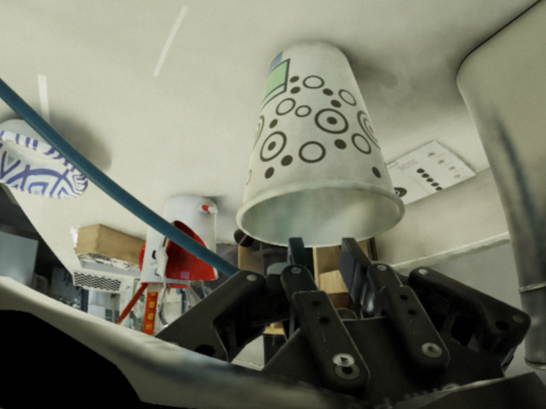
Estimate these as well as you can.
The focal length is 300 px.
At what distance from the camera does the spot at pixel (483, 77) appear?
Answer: 6.0 in.
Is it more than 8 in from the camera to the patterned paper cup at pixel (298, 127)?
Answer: No.
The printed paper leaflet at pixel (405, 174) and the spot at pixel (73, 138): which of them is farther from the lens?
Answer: The printed paper leaflet at pixel (405, 174).
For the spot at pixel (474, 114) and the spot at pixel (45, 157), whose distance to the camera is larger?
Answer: The spot at pixel (45, 157).
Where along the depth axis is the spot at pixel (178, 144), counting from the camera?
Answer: 11.2 in.
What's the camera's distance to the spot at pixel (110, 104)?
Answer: 8.7 in.
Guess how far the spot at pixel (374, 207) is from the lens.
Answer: 6.8 in.
